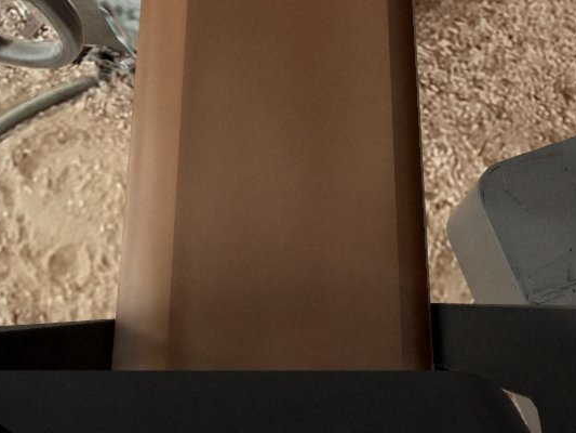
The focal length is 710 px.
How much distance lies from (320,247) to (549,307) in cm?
4.7

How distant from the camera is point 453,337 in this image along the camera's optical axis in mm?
104

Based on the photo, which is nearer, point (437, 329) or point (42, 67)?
point (437, 329)

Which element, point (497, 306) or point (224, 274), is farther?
point (224, 274)

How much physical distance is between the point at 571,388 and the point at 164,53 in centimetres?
9.0

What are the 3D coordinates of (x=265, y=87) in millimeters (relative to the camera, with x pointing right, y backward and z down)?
(-4, -121, -22)

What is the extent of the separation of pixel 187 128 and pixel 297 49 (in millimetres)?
24

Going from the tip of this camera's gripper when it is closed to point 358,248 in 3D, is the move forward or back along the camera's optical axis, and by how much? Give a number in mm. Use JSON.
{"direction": "back", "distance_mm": 23}

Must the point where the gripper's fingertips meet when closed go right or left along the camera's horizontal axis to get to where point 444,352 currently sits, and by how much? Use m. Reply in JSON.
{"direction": "right", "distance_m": 0.027}

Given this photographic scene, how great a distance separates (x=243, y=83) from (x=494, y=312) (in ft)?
0.19

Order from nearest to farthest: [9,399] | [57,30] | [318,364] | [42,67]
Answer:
[9,399] → [318,364] → [57,30] → [42,67]

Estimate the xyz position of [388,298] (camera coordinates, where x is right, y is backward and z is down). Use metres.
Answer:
(0.016, -0.110, 0.013)

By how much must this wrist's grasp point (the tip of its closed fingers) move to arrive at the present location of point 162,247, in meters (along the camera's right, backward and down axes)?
(-0.018, 0.020, -0.019)

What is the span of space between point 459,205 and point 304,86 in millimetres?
979

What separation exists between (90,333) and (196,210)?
0.082 ft

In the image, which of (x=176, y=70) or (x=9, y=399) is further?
(x=176, y=70)

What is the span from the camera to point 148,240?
11.8 cm

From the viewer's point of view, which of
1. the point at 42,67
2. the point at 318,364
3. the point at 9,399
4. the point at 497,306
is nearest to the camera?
the point at 9,399

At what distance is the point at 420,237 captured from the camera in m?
0.12

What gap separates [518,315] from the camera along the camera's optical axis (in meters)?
0.08

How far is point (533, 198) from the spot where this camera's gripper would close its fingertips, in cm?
88.7

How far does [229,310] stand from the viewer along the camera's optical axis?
110mm

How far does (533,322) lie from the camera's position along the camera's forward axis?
0.07 meters

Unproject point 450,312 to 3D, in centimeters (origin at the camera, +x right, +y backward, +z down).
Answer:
(2.4, -10.6, 1.4)

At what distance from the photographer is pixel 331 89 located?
0.12 metres

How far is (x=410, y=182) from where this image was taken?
0.389 ft

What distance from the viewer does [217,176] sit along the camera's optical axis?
0.12m
